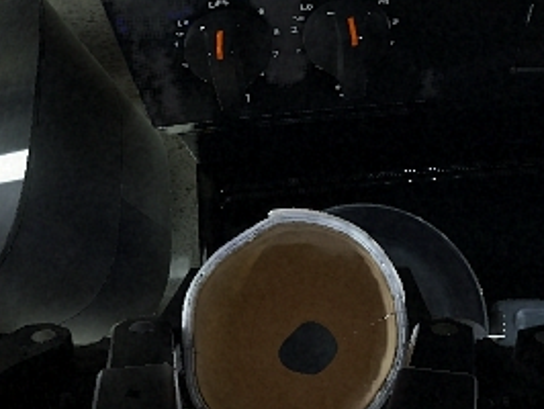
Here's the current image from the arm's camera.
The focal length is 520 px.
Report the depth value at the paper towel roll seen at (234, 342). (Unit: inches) It's 5.8 inches away.
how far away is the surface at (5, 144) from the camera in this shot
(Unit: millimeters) Maybe 285 millimeters.
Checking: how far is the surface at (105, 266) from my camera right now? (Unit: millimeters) Roughly 393 millimeters.
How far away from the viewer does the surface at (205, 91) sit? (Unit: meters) About 0.344 meters.
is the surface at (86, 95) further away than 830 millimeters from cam No
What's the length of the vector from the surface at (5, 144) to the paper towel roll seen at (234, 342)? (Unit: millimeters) Around 217 millimeters, point to point.
